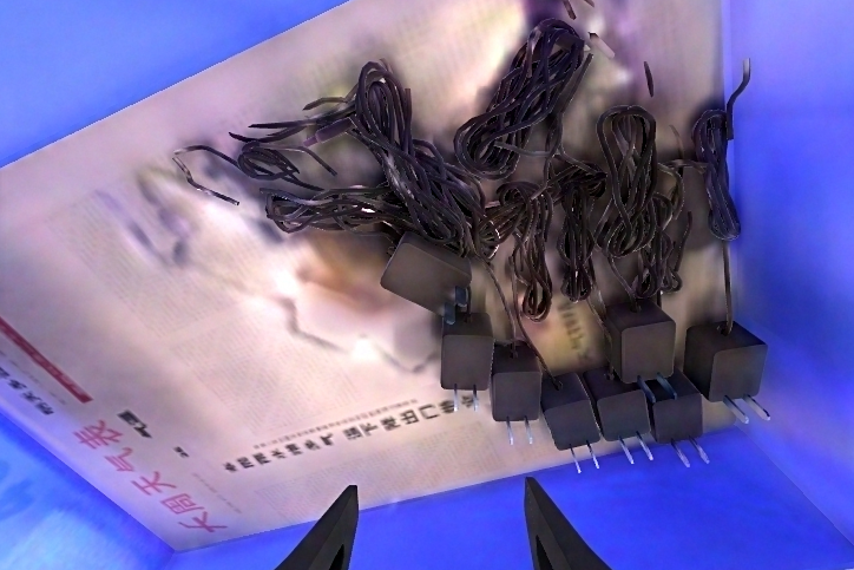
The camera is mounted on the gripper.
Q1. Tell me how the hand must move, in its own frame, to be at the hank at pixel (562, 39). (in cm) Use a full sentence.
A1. Using the gripper's own axes, the move from the fingertips to the hank at pixel (562, 39) is 5.8 cm right, 18.2 cm up and 7.1 cm forward.

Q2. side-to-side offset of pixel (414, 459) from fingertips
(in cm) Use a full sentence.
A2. Lining my fingers up with pixel (414, 459) takes a sideways move of 2.9 cm left.

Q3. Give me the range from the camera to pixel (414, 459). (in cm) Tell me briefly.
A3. Pixel (414, 459) sits 27.3 cm from the camera.

